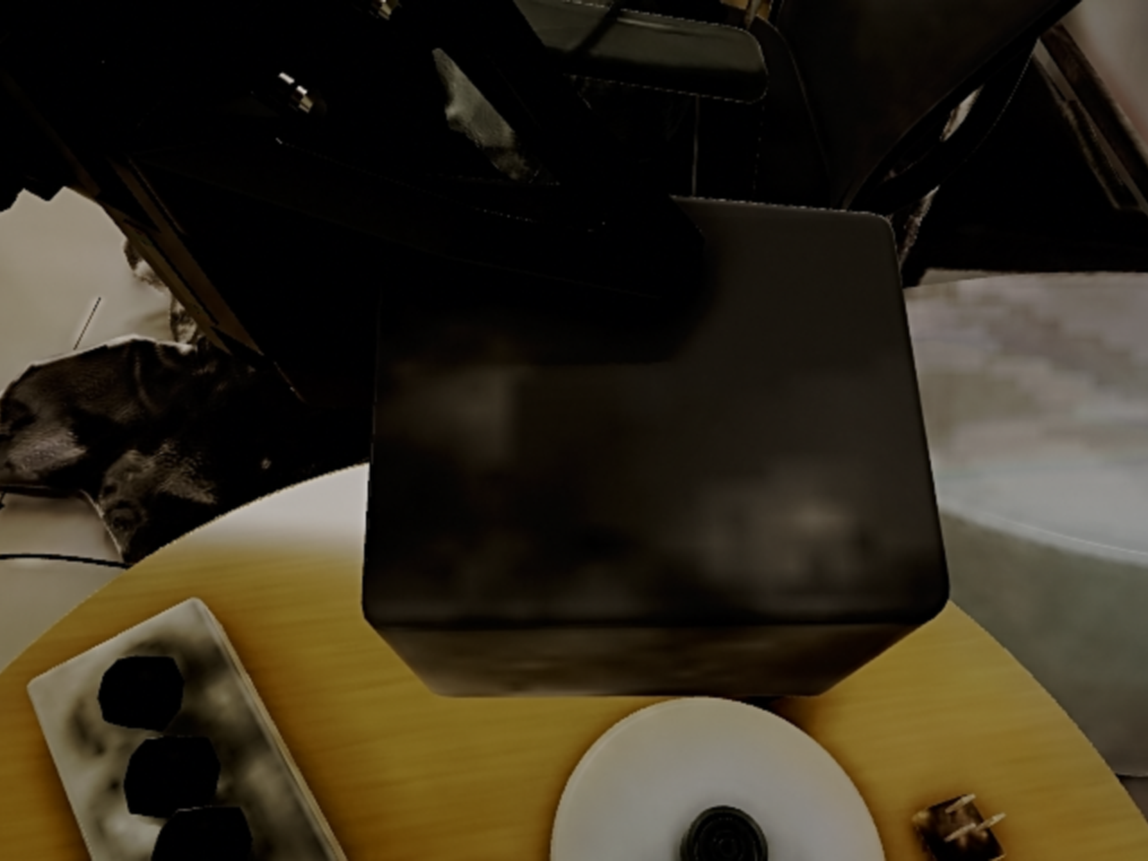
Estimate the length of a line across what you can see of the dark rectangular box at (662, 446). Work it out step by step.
Real size ≈ 8.2 cm
Endpoints: (369, 446), (929, 446)
Apparent size = 929 - 369 = 560 px
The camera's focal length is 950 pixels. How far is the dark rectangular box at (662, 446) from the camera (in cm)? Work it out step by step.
Depth = focal length × real size / apparent size = 950 × 8.2 / 560 = 13.9 cm
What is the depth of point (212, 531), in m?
0.512
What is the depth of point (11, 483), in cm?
131.1
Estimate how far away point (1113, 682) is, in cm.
101.1
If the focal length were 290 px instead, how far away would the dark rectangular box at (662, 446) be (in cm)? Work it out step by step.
Depth = focal length × real size / apparent size = 290 × 8.2 / 560 = 4.2 cm
